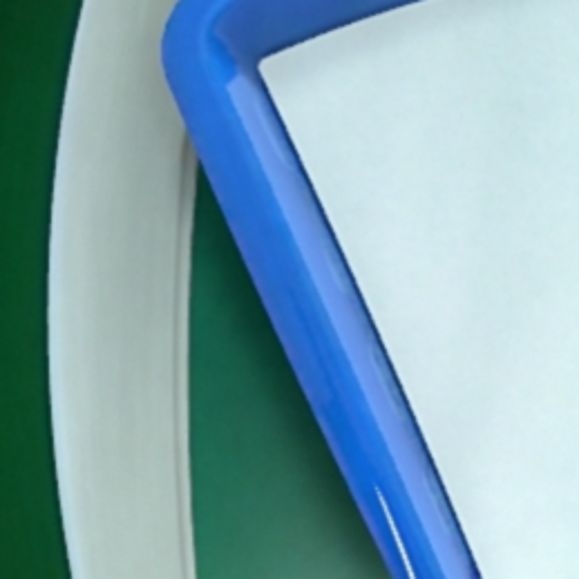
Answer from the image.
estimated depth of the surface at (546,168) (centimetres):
11.1
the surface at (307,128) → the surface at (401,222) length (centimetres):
3.0
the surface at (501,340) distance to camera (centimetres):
11.2
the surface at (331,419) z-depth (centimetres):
9.7
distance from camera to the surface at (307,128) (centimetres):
11.9
